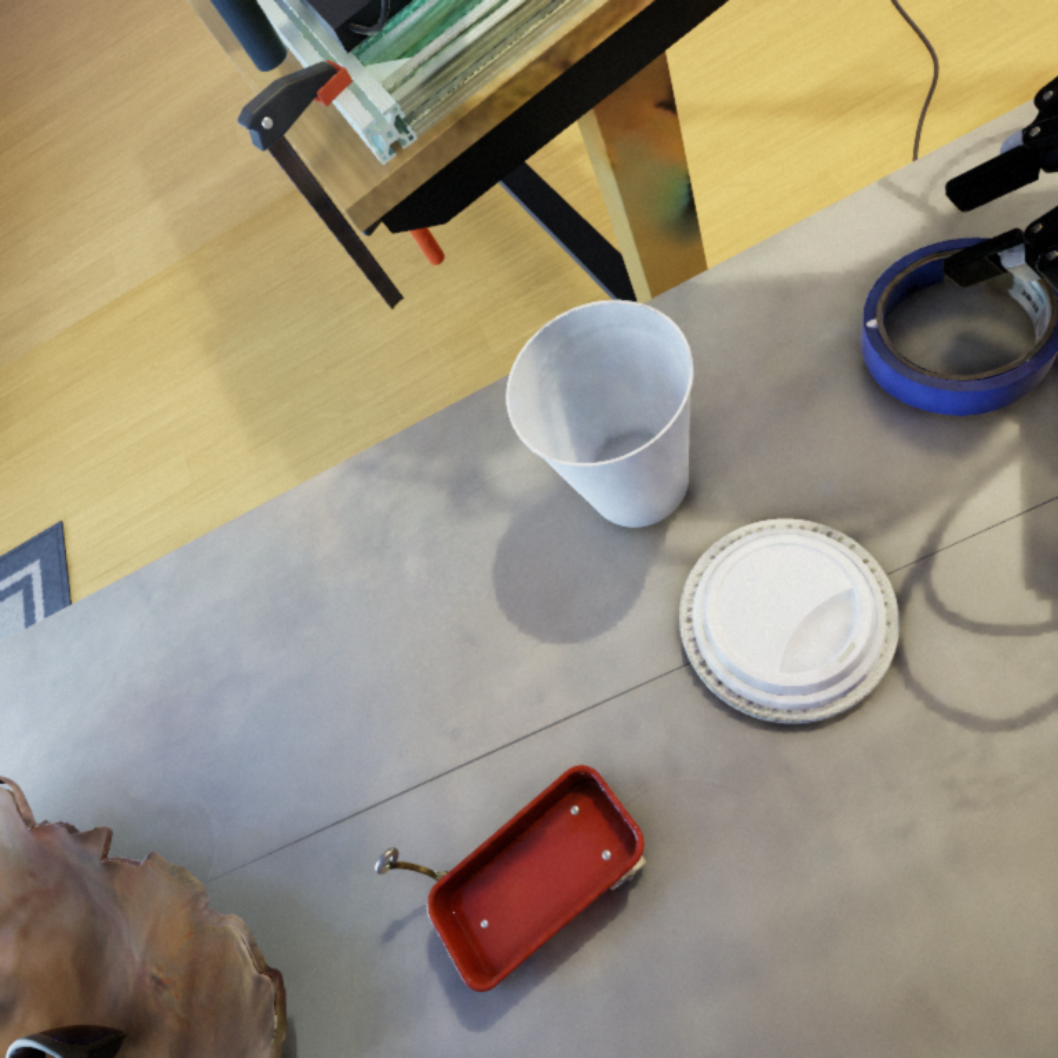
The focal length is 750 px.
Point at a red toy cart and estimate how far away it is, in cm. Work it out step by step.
Pixel: (571, 838)
Endpoints: (432, 925), (609, 786)
Span in the image = √((609 - 432)² + (925 - 786)²) = 225 px
Actual span ≈ 10.1 cm
Depth = focal length × actual span / span in the image = 750 × 10.1 / 225 = 33.7 cm
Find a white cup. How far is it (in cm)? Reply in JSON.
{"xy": [630, 424], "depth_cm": 43.7}
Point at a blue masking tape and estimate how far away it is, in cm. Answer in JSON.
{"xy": [963, 400], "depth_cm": 37.9}
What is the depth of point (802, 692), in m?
0.350
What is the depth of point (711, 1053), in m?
0.326
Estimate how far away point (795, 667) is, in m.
0.355
